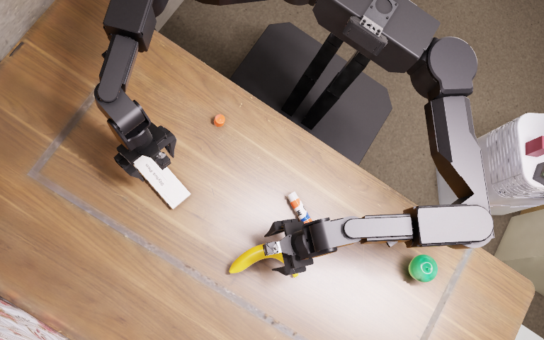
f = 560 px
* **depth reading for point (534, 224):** 2.31 meters
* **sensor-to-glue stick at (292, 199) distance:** 1.41 meters
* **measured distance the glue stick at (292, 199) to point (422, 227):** 0.36 meters
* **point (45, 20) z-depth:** 1.42 meters
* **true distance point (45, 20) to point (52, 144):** 0.33 meters
